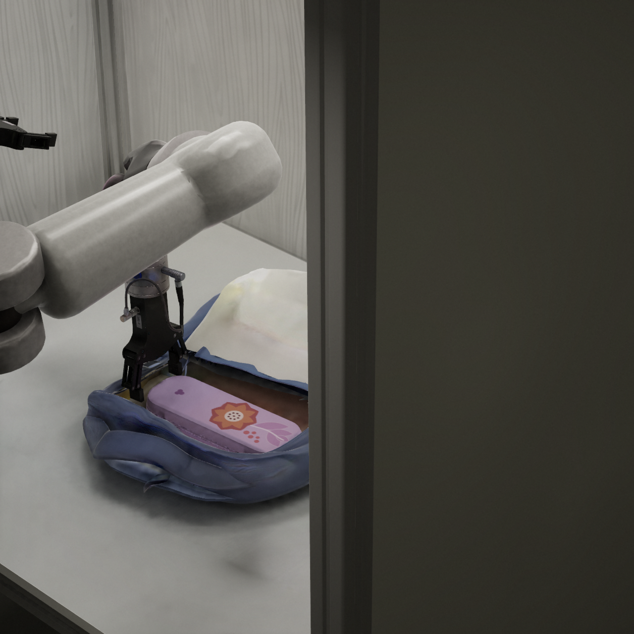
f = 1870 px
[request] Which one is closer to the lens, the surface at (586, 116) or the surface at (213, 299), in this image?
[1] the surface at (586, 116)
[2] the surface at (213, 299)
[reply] 1
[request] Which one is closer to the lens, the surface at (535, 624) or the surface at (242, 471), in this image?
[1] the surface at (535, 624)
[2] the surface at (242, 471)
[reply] 1
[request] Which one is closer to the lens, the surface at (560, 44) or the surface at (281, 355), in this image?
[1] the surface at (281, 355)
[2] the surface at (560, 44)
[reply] 2
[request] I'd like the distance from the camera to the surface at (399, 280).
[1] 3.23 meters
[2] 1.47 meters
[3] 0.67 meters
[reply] 2
